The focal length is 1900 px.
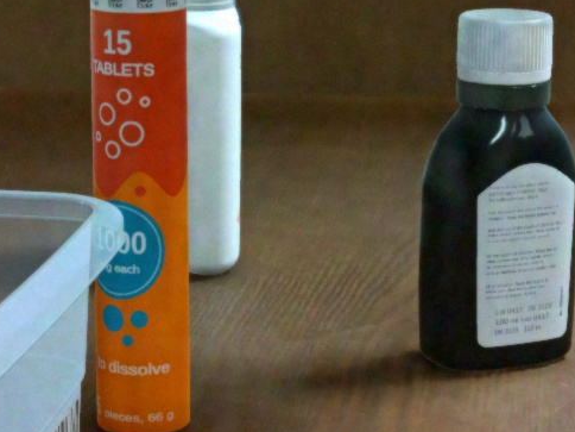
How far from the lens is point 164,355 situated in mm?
548

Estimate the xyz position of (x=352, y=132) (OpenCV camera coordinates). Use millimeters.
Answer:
(34, -43, 991)

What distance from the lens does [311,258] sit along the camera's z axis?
74.7 cm

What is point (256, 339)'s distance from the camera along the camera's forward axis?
64.4 centimetres

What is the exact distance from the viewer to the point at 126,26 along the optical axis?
1.718 ft

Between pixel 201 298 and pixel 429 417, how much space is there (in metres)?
0.14

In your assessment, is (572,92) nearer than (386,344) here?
No

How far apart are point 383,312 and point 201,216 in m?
0.08

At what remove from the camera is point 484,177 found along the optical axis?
0.59m

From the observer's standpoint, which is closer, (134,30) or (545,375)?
(134,30)

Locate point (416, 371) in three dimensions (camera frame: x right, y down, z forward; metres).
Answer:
(0.041, 0.050, 0.612)

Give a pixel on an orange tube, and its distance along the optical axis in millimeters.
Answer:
[150,282], 541 millimeters

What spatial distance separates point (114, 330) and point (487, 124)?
138 mm

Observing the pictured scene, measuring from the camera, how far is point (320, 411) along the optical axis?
576 millimetres

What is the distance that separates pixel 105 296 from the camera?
1.792ft

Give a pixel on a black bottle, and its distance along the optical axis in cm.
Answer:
(498, 258), 60.2 cm

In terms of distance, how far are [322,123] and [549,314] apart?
41.4cm

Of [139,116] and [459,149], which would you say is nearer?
[139,116]

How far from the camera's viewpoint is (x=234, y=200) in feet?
2.36
